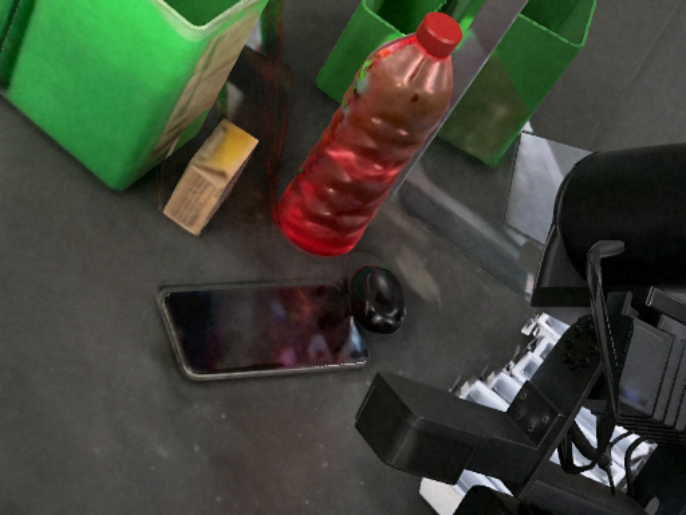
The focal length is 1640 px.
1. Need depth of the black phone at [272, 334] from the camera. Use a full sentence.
The black phone at [272, 334] lies at roughly 1.33 m from the camera.
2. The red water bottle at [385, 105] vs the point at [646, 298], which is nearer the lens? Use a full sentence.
Comparing the red water bottle at [385, 105] and the point at [646, 298], the smaller distance from the camera belongs to the point at [646, 298].
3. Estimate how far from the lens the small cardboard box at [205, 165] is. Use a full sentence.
Measured from the camera, the small cardboard box at [205, 165] is 1.33 m away.
